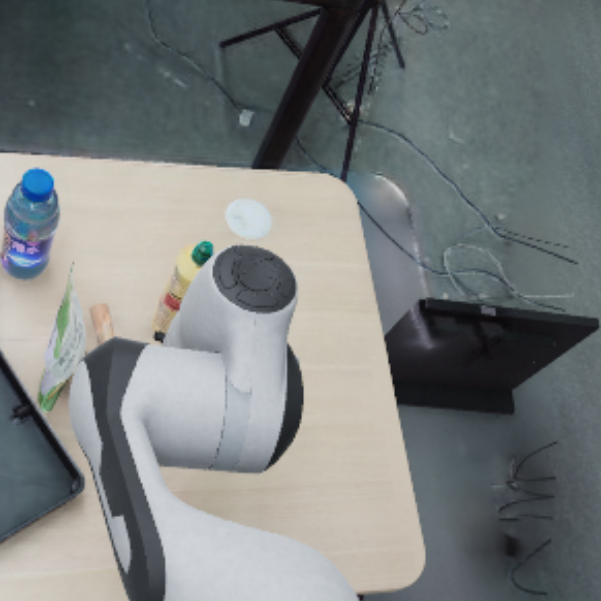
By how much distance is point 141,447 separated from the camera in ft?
2.104

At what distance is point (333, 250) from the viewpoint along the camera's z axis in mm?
1525

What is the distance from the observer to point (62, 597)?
114.3 centimetres

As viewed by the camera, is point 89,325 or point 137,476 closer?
point 137,476

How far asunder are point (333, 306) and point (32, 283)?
0.463m

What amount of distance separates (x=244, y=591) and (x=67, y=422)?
30.44 inches

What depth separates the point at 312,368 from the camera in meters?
1.412

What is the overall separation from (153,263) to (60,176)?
198 mm

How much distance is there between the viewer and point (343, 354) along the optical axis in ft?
4.728

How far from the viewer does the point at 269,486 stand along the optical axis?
130.2 cm

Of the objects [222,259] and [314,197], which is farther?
[314,197]

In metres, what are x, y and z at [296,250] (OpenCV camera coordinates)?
(-0.007, -0.079, 1.501)

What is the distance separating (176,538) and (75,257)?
2.840 feet

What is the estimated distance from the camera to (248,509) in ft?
4.187

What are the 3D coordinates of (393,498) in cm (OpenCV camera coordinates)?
(13.5, 28.9, 135.6)

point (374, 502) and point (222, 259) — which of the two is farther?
point (374, 502)

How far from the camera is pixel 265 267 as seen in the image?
74.3 cm
